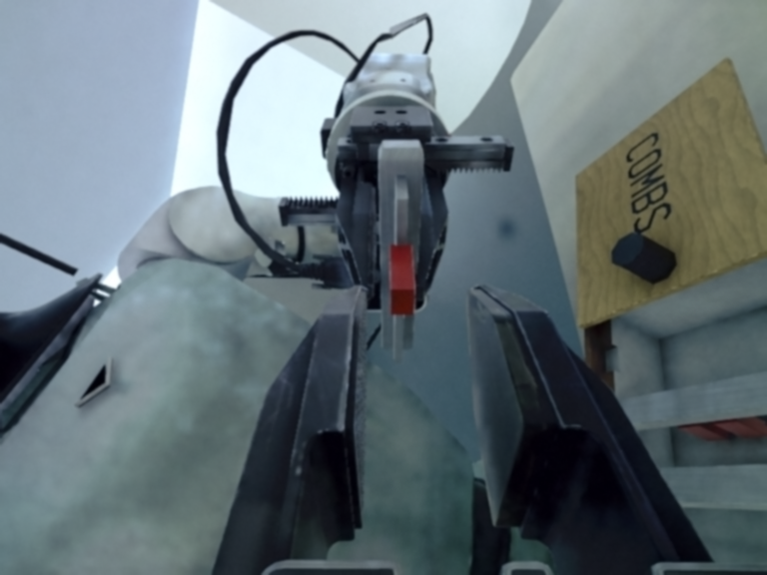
[INFO] pixel x=757, y=321 left or right of hand: right
[INFO] TCP lateral offset to pixel x=456, y=553: 41mm to the right
[INFO] gap fingertips pixel x=674, y=322: 175mm
